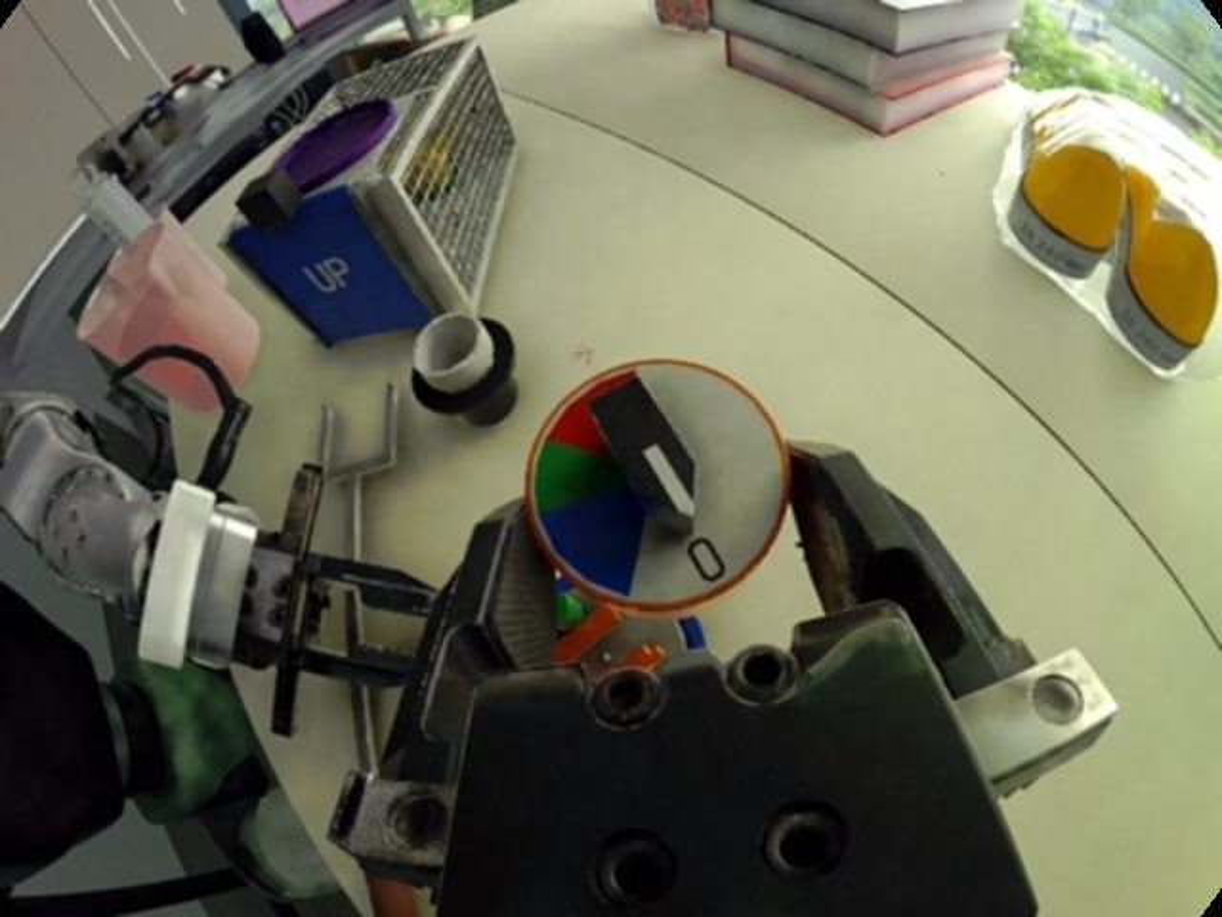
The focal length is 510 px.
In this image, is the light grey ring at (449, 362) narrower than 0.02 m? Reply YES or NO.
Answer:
NO
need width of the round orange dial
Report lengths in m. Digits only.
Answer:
0.050
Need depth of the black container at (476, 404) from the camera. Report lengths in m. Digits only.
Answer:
0.204
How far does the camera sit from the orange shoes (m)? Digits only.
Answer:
0.160
